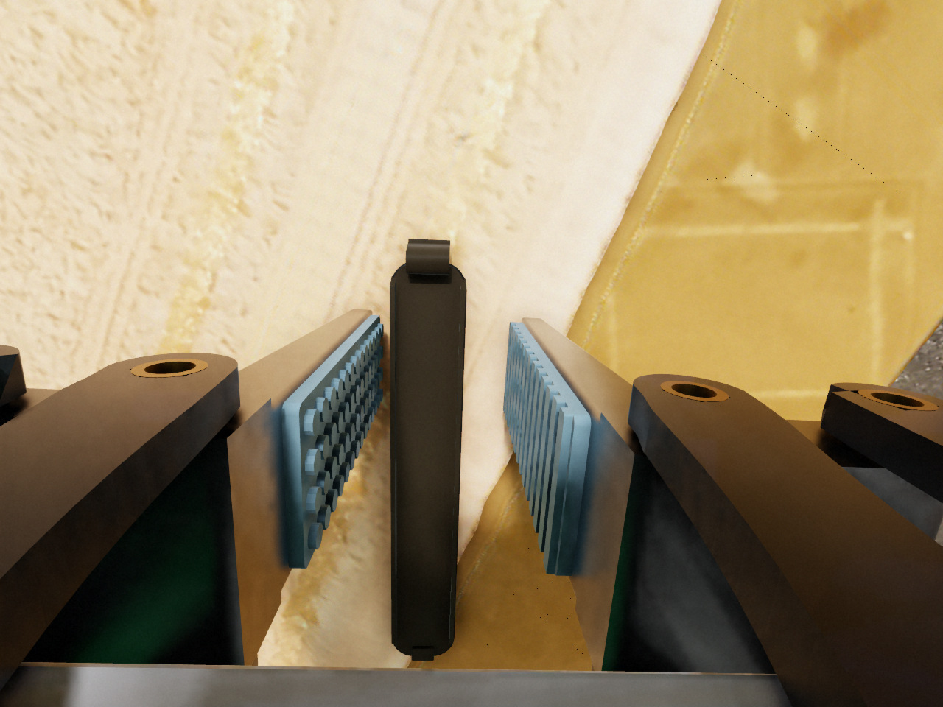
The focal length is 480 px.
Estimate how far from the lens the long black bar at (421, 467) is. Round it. 12 cm.
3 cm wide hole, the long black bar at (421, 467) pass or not Yes.
